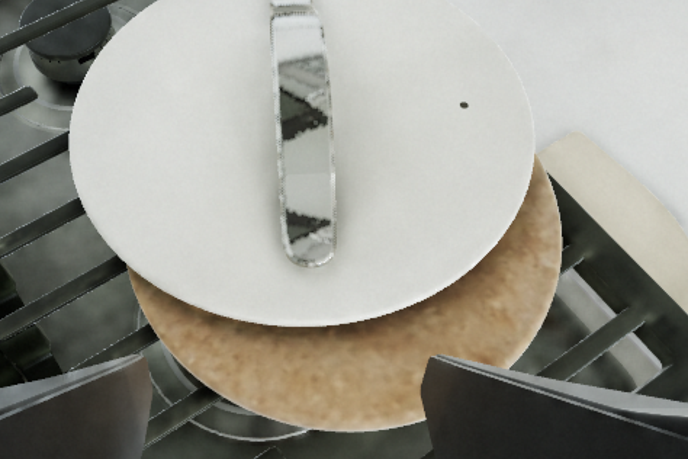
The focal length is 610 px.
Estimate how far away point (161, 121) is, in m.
0.264
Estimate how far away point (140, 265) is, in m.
0.235
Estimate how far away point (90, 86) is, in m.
0.275
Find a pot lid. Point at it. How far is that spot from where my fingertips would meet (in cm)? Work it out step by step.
Where the fingertips would meet: at (287, 372), depth ≈ 12.7 cm
Pot lid: at (280, 114), depth ≈ 23.0 cm
Forward = object depth - fingertip depth = 23.0 - 12.7 = 10.3 cm
Right of the fingertips ≈ 0.1 cm
Down from the fingertips ≈ -8.9 cm
Distance = √(forward² + right² + down²) = √(10.3² + 0.1² + (-8.9)²) = 13.6 cm
